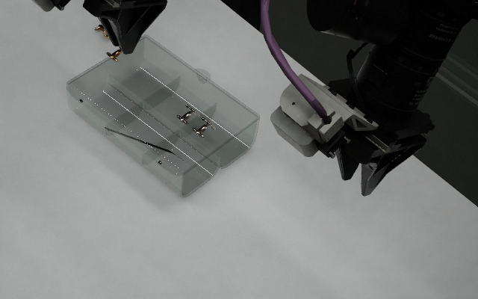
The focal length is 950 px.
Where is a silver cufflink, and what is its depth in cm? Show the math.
Location: (185, 116)
Edge pixels: (181, 121), (194, 109)
Size in the image = √((194 - 181)² + (121 - 109)²) = 18 px
Physical size ≈ 1.9 cm
Depth = focal length × physical size / size in the image = 950 × 1.9 / 18 = 100.3 cm
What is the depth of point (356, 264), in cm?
97.7
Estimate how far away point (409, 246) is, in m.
1.000
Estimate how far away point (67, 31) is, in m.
1.174
